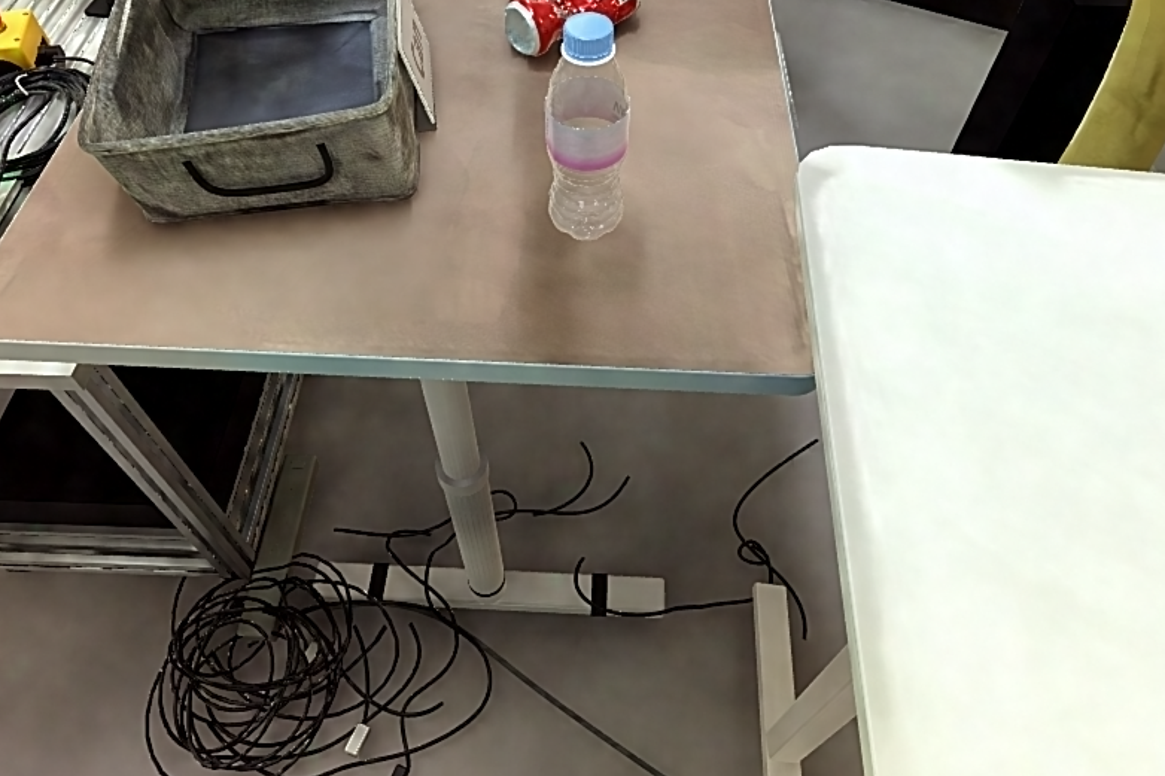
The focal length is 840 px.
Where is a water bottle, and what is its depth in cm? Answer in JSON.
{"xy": [601, 133], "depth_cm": 53.8}
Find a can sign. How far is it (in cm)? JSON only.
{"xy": [419, 42], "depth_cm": 72.7}
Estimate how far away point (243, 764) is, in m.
1.144
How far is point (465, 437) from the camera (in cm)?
87.9
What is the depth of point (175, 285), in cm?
60.0
